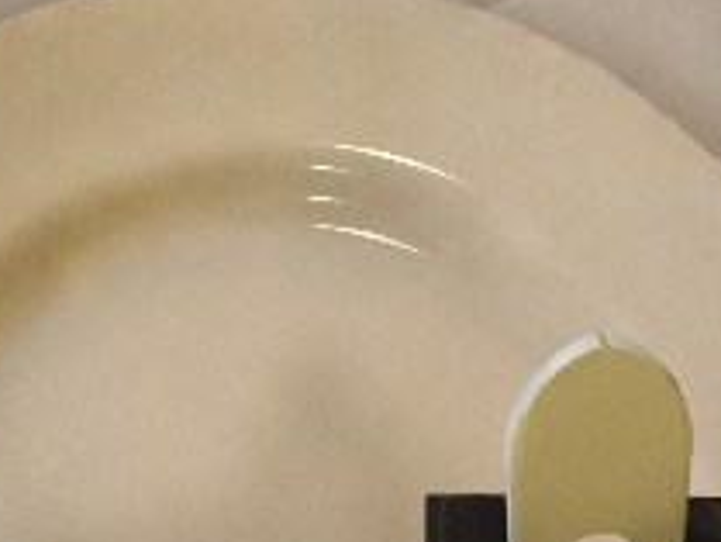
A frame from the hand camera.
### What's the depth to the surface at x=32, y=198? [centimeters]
33.9

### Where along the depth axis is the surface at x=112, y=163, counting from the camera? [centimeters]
34.3

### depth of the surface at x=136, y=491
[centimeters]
33.5

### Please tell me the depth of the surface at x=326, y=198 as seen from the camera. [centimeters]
35.2

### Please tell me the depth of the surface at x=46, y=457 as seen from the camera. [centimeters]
33.5

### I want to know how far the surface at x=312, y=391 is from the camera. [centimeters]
34.4

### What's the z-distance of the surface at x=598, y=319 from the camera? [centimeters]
34.9

